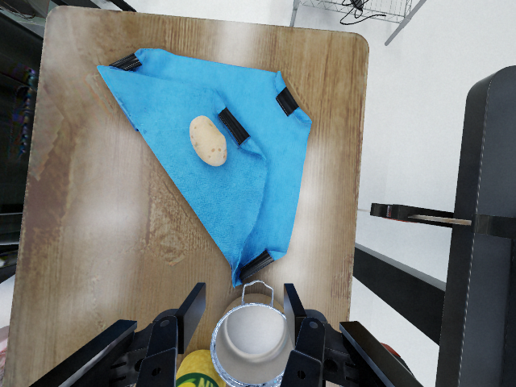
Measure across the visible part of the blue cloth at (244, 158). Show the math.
Real span ~ 28.4 cm
Edges: (179, 55), (291, 234)
Apparent span = sqrt((291 - 179)**2 + (234 - 55)**2) = 211 px
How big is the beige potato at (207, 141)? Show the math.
Real span ~ 5.7 cm
Edges: (191, 121), (224, 162)
Apparent span = sqrt((224 - 191)**2 + (162 - 121)**2) = 53 px
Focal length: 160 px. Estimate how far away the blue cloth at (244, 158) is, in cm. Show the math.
Depth = focal length * real span / apparent span = 160 * 28.4 / 211 = 21.5 cm
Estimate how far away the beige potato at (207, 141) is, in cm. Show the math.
Depth = focal length * real span / apparent span = 160 * 5.7 / 53 = 17.2 cm
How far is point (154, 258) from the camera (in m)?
0.209
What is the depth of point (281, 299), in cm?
20.9
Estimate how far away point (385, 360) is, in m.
0.060
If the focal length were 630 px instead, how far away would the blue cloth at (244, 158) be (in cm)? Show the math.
Depth = focal length * real span / apparent span = 630 * 28.4 / 211 = 84.8 cm
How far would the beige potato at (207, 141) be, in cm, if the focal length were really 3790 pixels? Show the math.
Depth = focal length * real span / apparent span = 3790 * 5.7 / 53 = 407.6 cm
